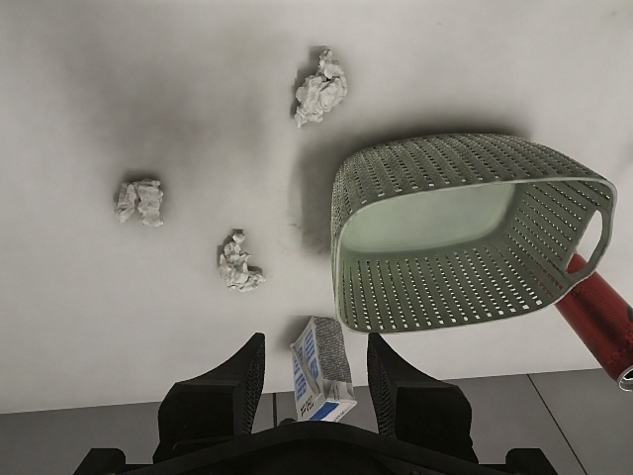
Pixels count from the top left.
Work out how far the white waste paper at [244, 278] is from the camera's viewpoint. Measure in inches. Approx. 14.4 in
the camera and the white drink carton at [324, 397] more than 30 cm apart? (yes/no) Yes
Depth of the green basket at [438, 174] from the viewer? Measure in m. Approx. 0.267 m
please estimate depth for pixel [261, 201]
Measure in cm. Approx. 35.8 cm
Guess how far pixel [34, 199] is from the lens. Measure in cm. Approx. 32.7 cm
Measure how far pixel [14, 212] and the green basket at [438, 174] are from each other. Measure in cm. Approx. 34.8 cm
